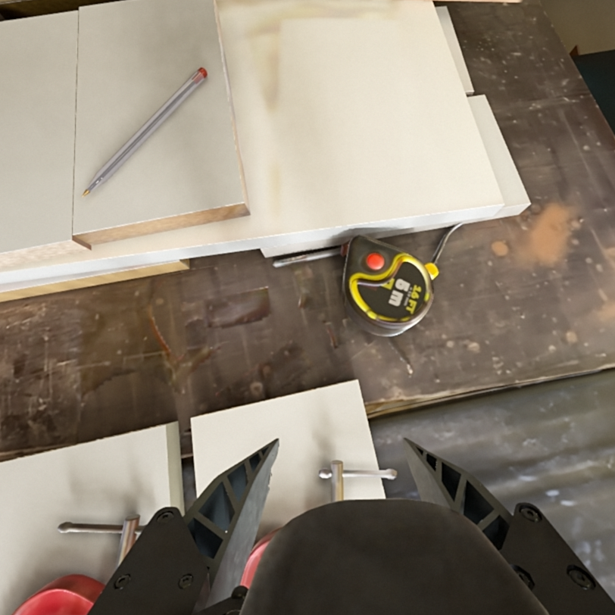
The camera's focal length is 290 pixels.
Find the difference in distance from the camera, the brown edged white panel located at 177,32 versus the spot at pixel 609,371.
Answer: 48 mm.
Estimate depth: the spot at pixel 62,2.
Answer: 347 mm.
How far into the scene is the black yellow tape measure located at 369,293, counting from the camera?
Answer: 209 mm.
What's the camera depth reading for the spot at pixel 276,250?
Answer: 252 mm.
